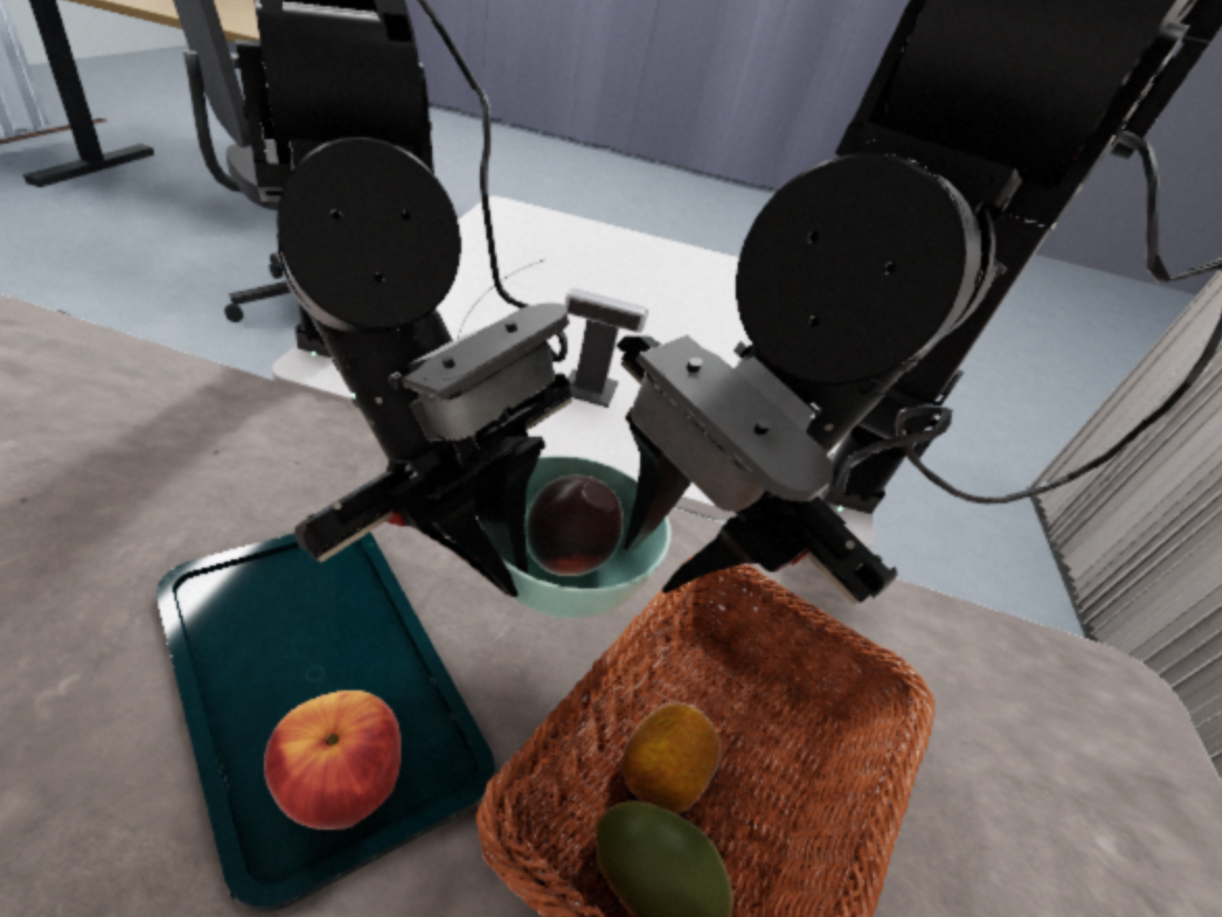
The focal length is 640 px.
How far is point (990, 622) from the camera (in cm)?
59.4
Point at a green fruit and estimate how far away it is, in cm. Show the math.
Pixel: (657, 857)
Edge pixels: (623, 902), (708, 838)
Apparent span = sqrt((708 - 623)^2 + (902 - 838)^2) = 106 px
Real span: about 5.7 cm
Depth = focal length * real span / apparent span = 640 * 5.7 / 106 = 34.4 cm
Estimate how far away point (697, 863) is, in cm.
34.4
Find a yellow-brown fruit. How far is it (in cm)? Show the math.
Pixel: (674, 766)
Edge pixels: (634, 731), (709, 781)
Apparent span = sqrt((709 - 634)^2 + (781 - 731)^2) = 90 px
Real span: about 5.4 cm
Depth = focal length * real span / apparent span = 640 * 5.4 / 90 = 38.4 cm
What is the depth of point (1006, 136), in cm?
20.2
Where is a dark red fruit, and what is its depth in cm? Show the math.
Pixel: (587, 537)
Edge pixels: (574, 476), (574, 575)
Apparent span = 575 - 476 = 99 px
Real span: about 6.3 cm
Depth = focal length * real span / apparent span = 640 * 6.3 / 99 = 40.7 cm
